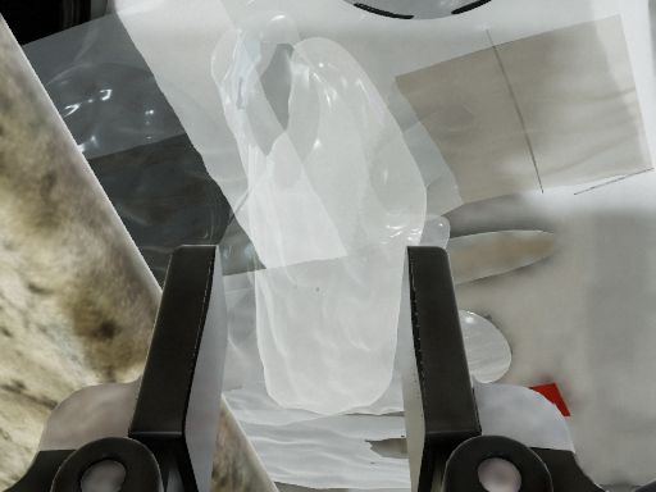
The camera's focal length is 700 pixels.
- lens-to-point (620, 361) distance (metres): 0.312
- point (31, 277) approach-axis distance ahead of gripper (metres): 0.044
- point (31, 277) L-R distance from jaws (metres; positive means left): 0.074
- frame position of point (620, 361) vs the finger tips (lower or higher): lower
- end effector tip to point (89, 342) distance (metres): 0.098
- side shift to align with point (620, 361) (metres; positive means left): -0.134
